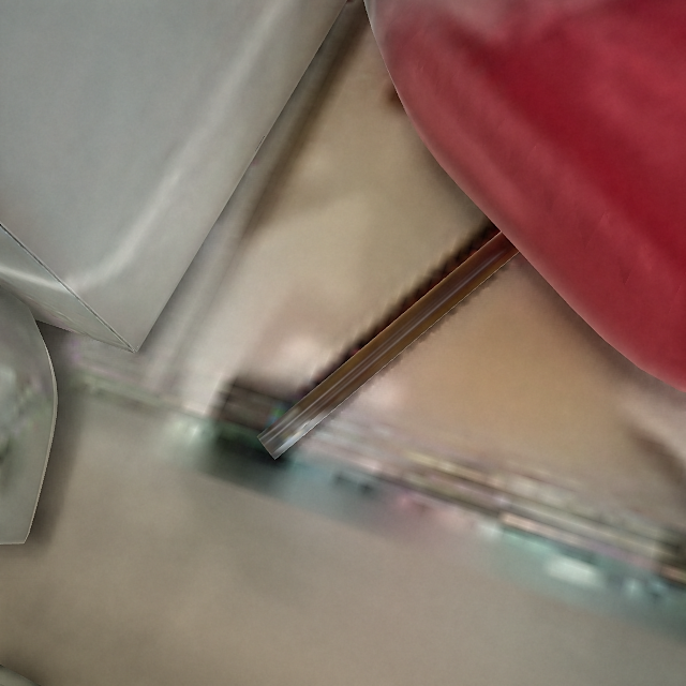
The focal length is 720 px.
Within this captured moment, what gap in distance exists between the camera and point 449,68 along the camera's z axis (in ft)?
0.42

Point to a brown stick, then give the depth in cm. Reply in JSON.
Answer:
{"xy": [301, 416], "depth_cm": 14.1}

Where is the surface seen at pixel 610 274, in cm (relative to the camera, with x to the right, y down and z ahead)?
(4.2, -1.1, 11.2)

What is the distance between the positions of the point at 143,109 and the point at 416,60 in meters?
0.05

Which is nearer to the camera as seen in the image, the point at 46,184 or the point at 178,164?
the point at 46,184

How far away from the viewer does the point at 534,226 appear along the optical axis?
4.80 inches

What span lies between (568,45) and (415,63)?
3.0 centimetres

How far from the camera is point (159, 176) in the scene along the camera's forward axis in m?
0.14

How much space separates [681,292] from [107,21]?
0.331 feet

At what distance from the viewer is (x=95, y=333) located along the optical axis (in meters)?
0.16

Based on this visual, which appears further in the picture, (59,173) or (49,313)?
(49,313)

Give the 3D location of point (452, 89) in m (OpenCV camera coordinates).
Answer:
(0.020, -0.045, 0.128)

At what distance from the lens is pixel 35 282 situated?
5.34 inches

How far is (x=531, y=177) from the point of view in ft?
0.39

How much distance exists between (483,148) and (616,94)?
2.3 centimetres

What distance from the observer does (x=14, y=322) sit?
0.14 m

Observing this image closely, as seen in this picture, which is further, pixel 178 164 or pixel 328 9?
pixel 328 9

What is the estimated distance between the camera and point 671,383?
121 millimetres
